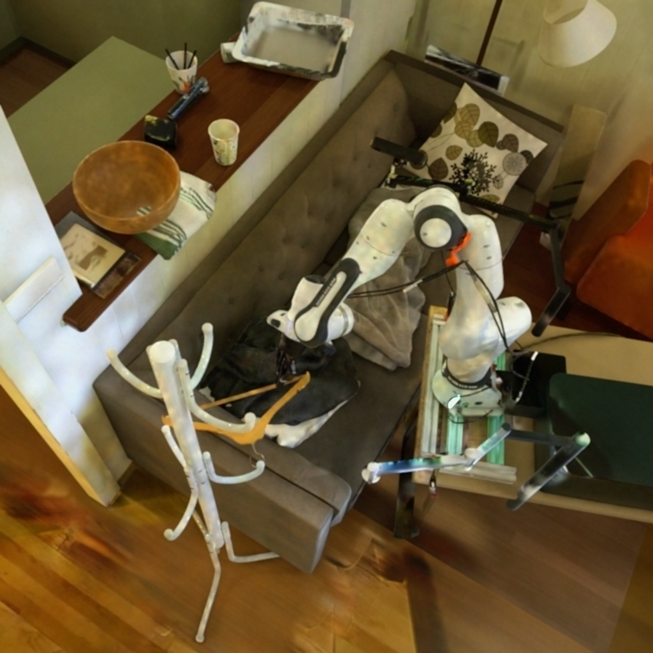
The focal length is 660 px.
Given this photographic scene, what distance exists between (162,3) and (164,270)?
1.551 metres

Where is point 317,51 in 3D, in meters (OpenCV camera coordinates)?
(-0.030, -0.946, 2.289)

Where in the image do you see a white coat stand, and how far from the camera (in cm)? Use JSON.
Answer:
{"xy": [176, 402], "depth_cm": 117.3}

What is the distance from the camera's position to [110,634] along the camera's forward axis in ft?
7.430

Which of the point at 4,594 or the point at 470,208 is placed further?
the point at 470,208

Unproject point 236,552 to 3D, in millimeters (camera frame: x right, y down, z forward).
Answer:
(-328, 828, 2433)

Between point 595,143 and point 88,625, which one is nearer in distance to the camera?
point 88,625

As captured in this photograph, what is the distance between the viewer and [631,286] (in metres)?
2.703

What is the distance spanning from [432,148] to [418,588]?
1751mm

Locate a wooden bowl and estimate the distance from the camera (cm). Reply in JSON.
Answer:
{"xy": [111, 195], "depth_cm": 185.9}

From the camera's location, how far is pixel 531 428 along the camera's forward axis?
6.475ft

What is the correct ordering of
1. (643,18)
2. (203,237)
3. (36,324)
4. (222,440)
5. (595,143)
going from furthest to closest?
(595,143), (643,18), (203,237), (222,440), (36,324)

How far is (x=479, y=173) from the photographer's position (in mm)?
2717

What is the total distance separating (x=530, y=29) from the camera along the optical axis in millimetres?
2778

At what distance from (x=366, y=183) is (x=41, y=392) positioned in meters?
1.564

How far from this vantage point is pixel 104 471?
230.7 centimetres

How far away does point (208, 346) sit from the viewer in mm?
1276

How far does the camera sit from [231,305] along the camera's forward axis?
2239mm

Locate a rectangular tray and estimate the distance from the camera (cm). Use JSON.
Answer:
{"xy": [296, 37], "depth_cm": 232.0}

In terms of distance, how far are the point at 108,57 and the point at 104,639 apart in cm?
205.5
